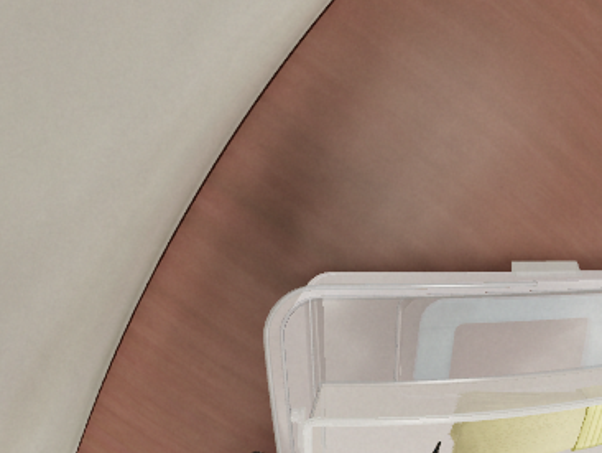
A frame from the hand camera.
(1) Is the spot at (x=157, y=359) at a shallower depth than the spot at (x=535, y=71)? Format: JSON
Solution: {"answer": false}
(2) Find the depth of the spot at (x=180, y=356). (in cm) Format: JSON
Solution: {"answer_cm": 22.5}
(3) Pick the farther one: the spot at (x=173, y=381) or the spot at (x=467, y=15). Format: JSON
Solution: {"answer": "spot at (x=173, y=381)"}
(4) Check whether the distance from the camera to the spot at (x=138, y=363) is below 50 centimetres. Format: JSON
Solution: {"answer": true}
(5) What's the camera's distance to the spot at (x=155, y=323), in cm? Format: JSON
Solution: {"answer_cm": 22.4}
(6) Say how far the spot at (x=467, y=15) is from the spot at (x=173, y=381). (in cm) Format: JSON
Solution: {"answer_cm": 26.3}
